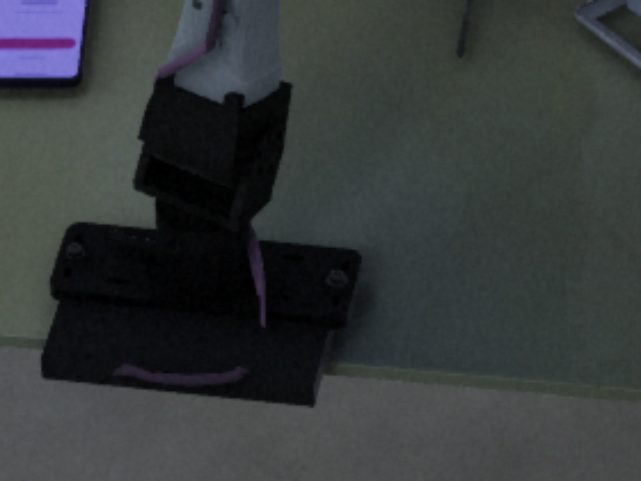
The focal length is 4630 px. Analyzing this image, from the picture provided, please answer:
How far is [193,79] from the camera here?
2.956m

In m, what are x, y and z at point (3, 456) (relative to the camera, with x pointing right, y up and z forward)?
(-0.278, -0.190, 4.054)

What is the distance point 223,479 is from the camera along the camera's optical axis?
13.208 feet

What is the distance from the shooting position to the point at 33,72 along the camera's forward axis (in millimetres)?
3228

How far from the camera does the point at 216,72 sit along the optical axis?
2944 millimetres

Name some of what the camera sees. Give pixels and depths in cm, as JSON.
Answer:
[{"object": "phone", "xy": [37, 49], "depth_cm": 324.8}]

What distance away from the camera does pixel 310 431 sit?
406.9 cm

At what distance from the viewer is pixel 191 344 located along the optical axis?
118.29 inches

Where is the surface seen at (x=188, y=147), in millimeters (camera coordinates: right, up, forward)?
(-85, 60, 2972)

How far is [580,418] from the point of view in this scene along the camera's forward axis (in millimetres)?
4075

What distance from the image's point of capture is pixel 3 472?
13.250 feet
